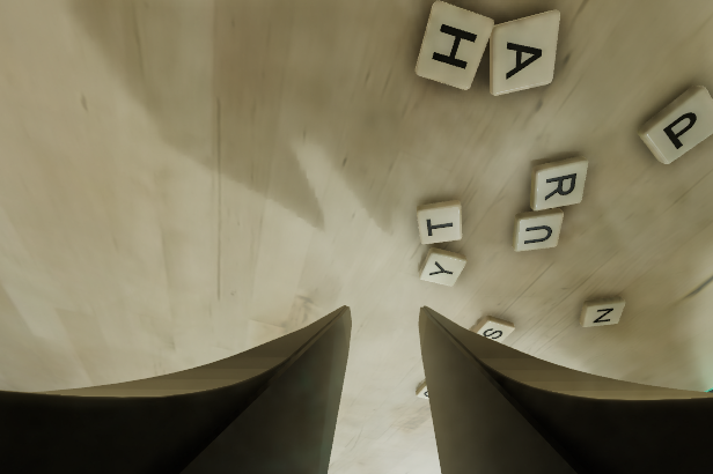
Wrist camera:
Q: Please report the left/right offset of the letter tile located at (512,63) from the gripper. Measure in inches.
A: 1.6 inches to the right.
Q: 0.7 inches forward along the gripper axis — would that still leave it short of the letter tile located at (512,63)? Write 1 for yes and 0 for no.
A: 1
